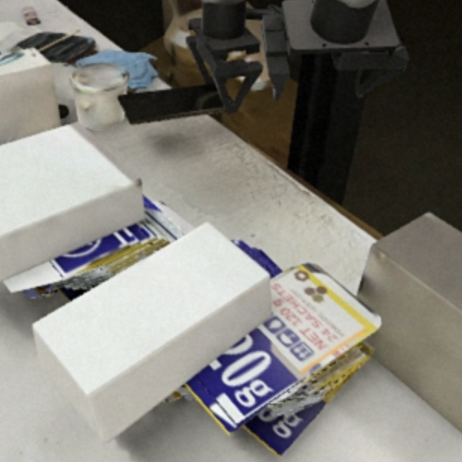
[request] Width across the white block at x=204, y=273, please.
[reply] Looks like 0.101 metres.
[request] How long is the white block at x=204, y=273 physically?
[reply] I'd say 0.182 metres.
